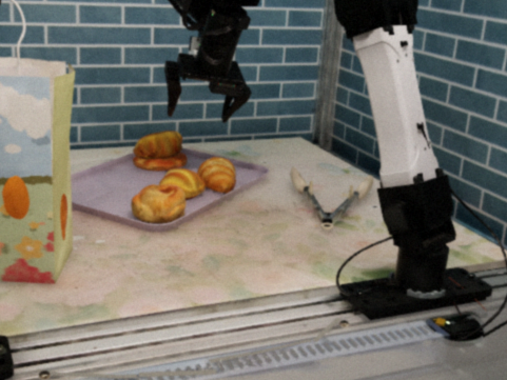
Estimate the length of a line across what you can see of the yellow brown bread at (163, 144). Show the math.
Real span ≈ 8.6 cm
Endpoints: (136, 144), (181, 144)
Span in the image = 181 - 136 = 45 px
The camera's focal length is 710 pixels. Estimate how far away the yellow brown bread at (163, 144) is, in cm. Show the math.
Distance = focal length × real span / span in the image = 710 × 8.6 / 45 = 135.7 cm
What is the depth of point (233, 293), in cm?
91.2
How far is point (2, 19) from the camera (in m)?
1.35
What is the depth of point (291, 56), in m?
1.62
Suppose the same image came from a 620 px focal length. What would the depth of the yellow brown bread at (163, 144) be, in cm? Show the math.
Distance = focal length × real span / span in the image = 620 × 8.6 / 45 = 118.5 cm
